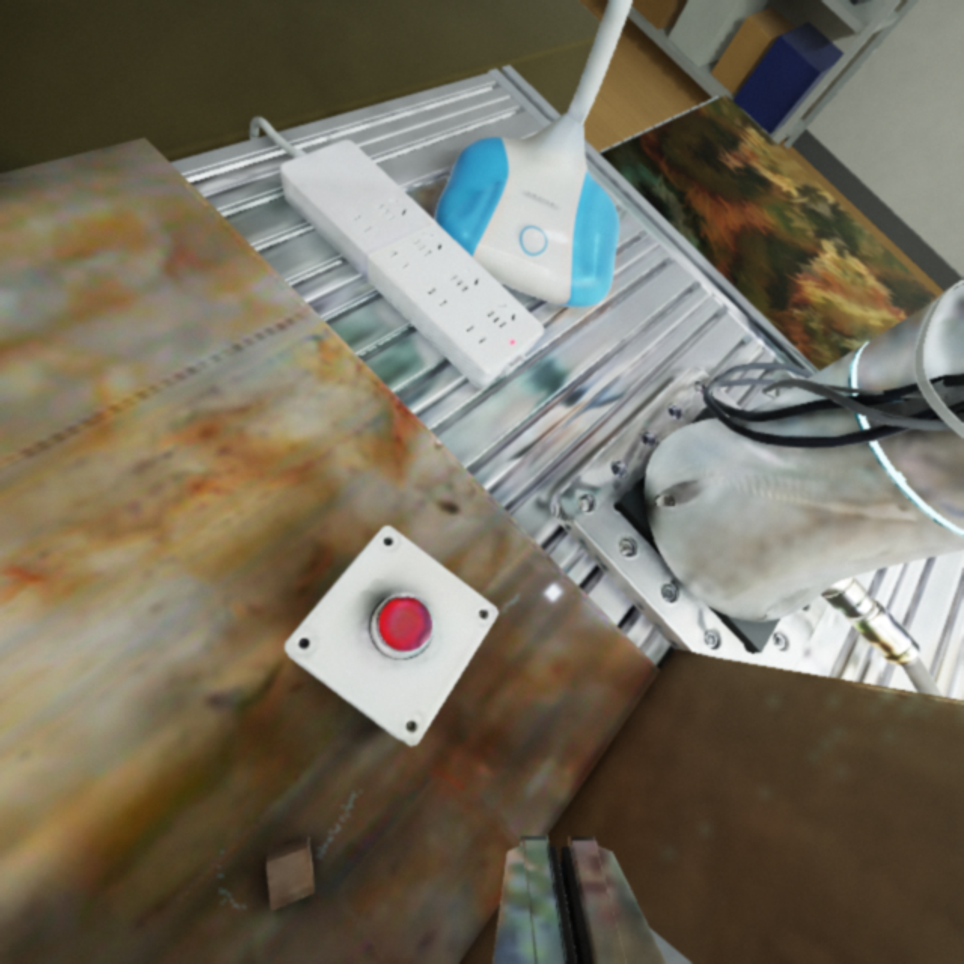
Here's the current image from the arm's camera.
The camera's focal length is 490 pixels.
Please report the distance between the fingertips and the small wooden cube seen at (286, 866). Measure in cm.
20.9
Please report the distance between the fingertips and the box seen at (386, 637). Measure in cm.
13.1
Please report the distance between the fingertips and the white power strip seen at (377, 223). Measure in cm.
41.7
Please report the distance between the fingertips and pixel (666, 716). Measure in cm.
25.6
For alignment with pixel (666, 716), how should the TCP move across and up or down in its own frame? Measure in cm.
right 10.4; down 10.5
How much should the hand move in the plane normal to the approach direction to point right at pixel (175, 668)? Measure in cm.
left 18.1; down 5.0
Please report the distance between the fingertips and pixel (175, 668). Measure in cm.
25.2
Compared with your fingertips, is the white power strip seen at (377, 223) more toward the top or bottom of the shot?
top
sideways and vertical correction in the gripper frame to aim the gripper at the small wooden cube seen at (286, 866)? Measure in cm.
left 10.8; down 12.8
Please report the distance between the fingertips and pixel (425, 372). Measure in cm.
35.3
